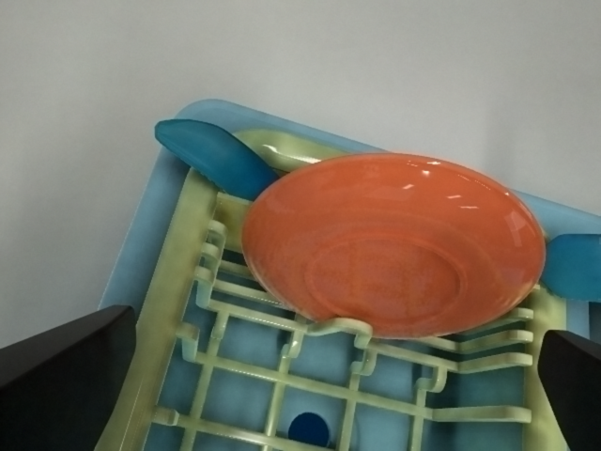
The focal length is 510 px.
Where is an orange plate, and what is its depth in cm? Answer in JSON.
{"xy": [454, 222], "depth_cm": 14.2}
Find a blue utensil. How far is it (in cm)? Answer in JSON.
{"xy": [235, 157], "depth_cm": 16.7}
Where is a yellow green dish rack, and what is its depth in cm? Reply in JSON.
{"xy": [153, 329], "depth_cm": 14.9}
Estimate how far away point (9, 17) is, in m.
0.296
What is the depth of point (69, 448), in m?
0.083
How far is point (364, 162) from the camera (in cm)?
13.8
